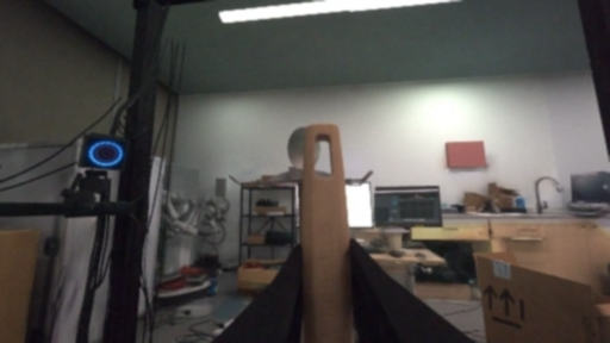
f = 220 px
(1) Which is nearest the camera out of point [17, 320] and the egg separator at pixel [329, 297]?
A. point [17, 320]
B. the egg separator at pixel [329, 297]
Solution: B
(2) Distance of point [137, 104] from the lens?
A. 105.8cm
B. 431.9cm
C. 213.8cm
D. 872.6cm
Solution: A
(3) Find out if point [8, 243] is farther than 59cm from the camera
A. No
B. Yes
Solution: B
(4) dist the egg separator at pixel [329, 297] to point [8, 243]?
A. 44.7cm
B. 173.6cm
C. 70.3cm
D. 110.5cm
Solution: B
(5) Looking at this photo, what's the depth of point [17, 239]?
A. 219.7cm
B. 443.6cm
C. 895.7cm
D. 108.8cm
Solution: D
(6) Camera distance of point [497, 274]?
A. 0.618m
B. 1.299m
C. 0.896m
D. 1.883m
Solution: B
